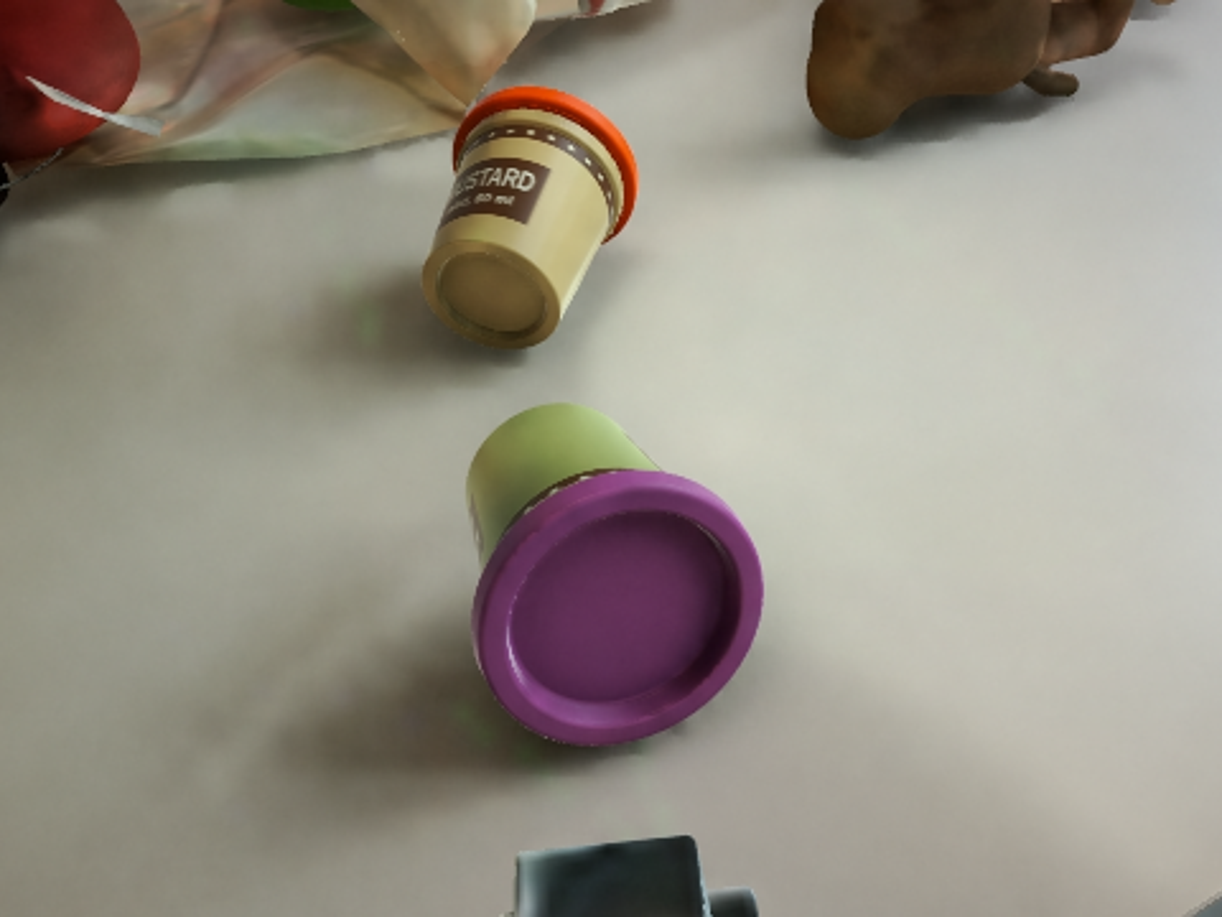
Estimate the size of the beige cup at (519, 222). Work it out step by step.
Actual size ≈ 6.3 cm
Edges: (463, 336), (570, 122)
Size in the image = sqrt((570 - 463)^2 + (336 - 122)^2) = 239 px
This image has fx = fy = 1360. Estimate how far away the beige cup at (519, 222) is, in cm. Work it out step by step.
Distance = focal length * actual size / size in the image = 1360 * 6.3 / 239 = 35.8 cm
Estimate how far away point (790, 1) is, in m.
0.529
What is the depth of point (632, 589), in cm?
24.0
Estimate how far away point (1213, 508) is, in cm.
28.1
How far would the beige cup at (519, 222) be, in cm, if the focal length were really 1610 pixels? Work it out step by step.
Distance = focal length * actual size / size in the image = 1610 * 6.3 / 239 = 42.4 cm
